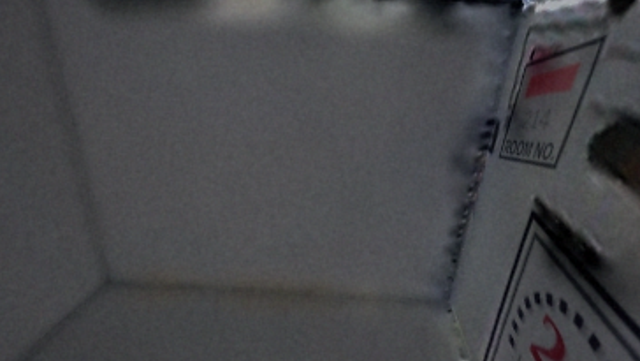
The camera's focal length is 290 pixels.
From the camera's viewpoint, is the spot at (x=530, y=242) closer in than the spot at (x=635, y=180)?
No

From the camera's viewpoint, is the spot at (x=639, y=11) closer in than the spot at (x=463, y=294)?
Yes

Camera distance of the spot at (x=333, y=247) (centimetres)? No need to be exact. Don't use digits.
Thirty-five centimetres

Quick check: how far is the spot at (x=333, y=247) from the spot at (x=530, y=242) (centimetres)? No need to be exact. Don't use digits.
Twenty centimetres

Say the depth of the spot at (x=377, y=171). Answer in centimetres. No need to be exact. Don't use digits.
Thirty-one centimetres

